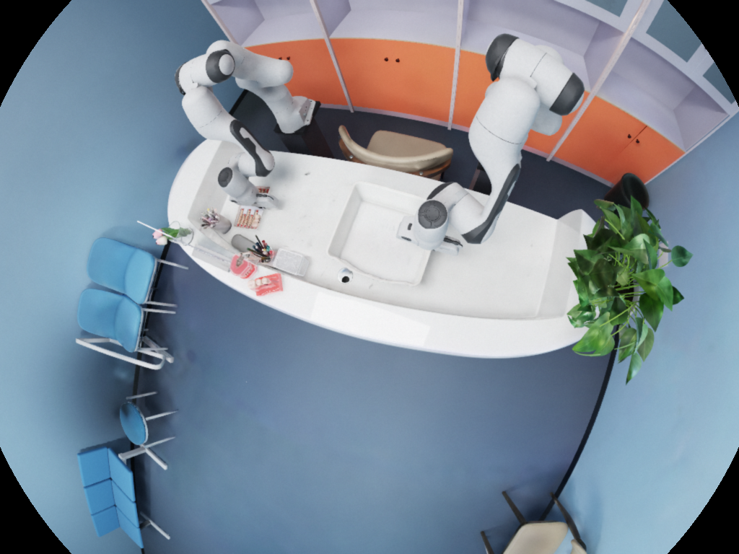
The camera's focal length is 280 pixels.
**Question:** Tell me whether the potted plant at pixel (624,276) is closer to the camera than the beige chair at pixel (533,540).
**Answer:** yep

**Question:** what depth is the orange cabinet doors at pixel (417,87) at
Report lengths in m. Round it.
**Answer:** 1.6m

**Question:** Could you estimate how far the point at (290,179) is from the camera? Report lengths in m. Round it.
**Answer:** 1.1m

**Question:** Using depth, how far is the point at (452,469) from the beige chair at pixel (533,540)? Report lengths in m. Round it.
**Answer:** 0.8m

**Question:** The point at (244,66) is it farther from camera than the point at (341,355)?
**Answer:** nope

**Question:** Please compare the point at (382,178) and the point at (452,469) and say which is nearer to the camera.
**Answer:** the point at (382,178)

**Question:** Say whether the blue chair at pixel (146,275) sits closer to the lens than the point at (322,101) does.
**Answer:** yep

**Question:** For this image, determine the depth of the point at (532,414). Report lengths in m. Round it.
**Answer:** 1.5m

